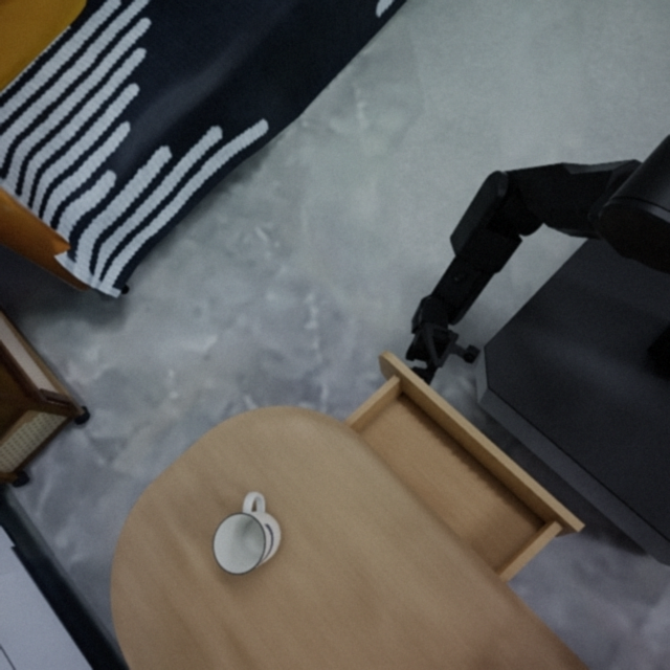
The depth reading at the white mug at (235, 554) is seventy centimetres.
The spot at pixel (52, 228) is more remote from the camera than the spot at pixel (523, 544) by forty centimetres.
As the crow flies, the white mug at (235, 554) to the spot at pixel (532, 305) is seventy-five centimetres.
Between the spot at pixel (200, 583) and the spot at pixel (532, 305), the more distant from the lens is the spot at pixel (532, 305).
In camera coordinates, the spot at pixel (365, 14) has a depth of one hundred forty-nine centimetres.
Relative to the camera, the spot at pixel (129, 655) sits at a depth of seventy-three centimetres.
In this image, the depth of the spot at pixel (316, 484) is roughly seventy-five centimetres.
